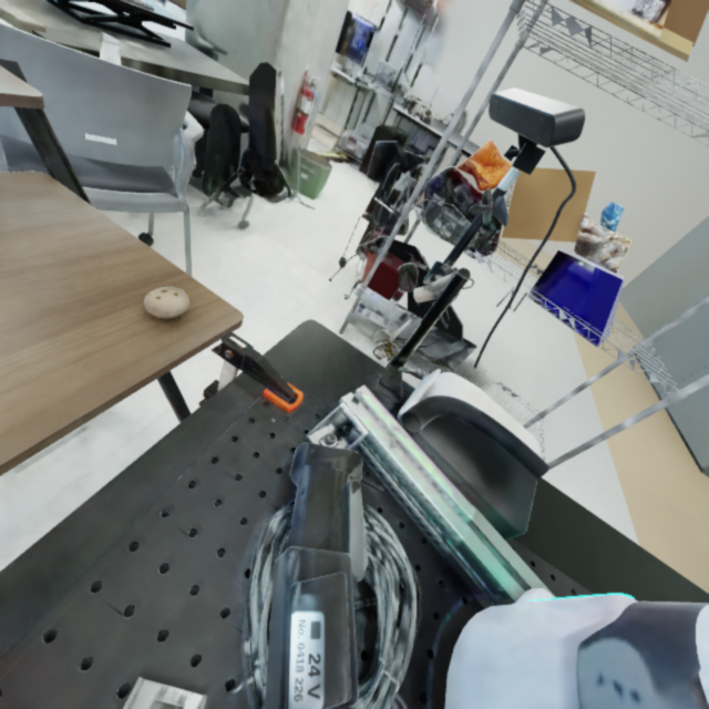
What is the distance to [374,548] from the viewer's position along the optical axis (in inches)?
9.64

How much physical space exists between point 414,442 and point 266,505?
0.153m

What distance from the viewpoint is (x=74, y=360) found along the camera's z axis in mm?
358

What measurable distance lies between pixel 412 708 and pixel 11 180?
832 millimetres

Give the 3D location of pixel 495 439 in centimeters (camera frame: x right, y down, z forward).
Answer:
(16.2, 9.7, 36.6)

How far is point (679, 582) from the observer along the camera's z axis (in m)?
0.429

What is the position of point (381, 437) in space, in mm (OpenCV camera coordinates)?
(27, 82, 314)

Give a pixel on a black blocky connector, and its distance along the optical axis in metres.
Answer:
[317, 654], 0.156 metres

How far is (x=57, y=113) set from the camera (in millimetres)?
816

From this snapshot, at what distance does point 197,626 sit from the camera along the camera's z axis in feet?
0.659

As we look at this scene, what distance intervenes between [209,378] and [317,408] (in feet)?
3.336

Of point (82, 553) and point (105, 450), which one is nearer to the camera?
point (82, 553)

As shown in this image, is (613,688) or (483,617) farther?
(483,617)

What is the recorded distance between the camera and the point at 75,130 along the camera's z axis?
2.801 feet

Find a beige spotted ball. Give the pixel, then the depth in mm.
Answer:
[170,302], 426 mm

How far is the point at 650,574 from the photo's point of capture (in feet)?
1.365

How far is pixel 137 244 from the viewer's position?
20.63 inches

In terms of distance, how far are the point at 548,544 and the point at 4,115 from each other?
1438mm

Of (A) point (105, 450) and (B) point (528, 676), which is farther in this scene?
(A) point (105, 450)
